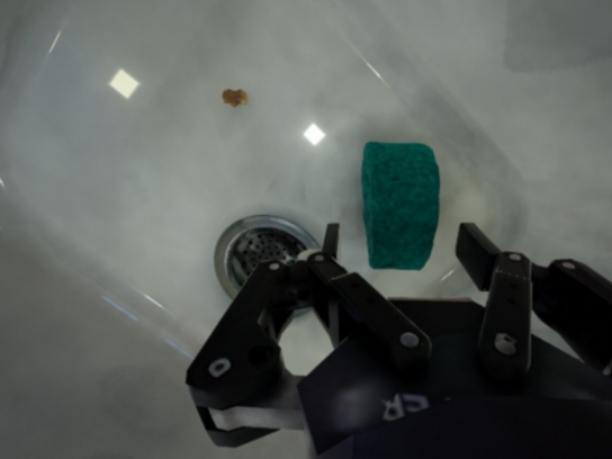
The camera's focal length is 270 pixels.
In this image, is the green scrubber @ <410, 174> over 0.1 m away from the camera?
Yep.

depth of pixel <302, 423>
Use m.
0.072

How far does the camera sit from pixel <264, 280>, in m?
0.108

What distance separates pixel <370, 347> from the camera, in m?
0.077

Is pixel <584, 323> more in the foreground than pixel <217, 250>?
Yep.

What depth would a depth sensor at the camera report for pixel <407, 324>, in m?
0.074

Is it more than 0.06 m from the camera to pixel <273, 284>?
Yep.

